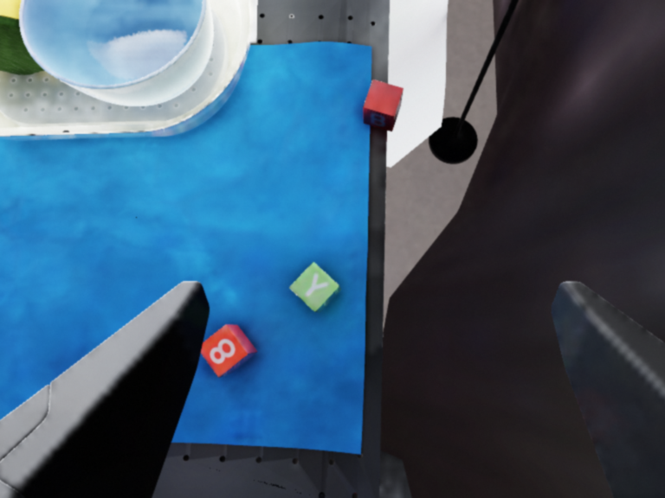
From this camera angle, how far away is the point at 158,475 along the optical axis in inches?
3.44

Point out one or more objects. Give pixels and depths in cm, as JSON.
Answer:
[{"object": "green cube", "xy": [314, 292], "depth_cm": 33.6}, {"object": "red cube", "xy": [377, 113], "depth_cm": 36.6}]

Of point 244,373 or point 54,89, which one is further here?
point 54,89

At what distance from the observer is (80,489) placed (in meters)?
0.067

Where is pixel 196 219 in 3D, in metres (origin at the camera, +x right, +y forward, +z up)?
(-0.123, 0.390, 0.027)

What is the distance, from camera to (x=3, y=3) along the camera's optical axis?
0.357 m

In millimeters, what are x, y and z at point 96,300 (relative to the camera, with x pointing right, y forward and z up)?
(-206, 383, -46)

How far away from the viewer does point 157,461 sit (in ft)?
0.284

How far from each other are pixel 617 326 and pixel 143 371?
0.301 ft

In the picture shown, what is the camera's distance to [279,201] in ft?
1.266

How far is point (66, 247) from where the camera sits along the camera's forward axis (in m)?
0.395

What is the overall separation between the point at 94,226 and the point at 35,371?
132mm

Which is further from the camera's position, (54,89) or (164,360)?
(54,89)

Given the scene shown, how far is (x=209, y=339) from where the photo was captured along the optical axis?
33.7cm

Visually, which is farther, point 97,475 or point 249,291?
point 249,291

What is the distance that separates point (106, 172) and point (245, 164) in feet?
0.427

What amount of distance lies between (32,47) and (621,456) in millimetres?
444

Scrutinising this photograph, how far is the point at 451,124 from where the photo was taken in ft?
3.804
